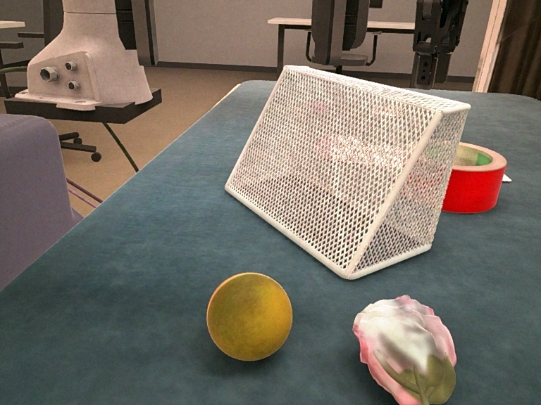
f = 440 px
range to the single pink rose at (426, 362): 208mm.
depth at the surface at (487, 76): 1111mm.
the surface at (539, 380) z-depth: 242mm.
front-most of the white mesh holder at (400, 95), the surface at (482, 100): The white mesh holder at (400, 95).
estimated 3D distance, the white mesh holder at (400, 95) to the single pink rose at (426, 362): 206mm.
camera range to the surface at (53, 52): 697mm.
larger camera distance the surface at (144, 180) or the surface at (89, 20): The surface at (89, 20).
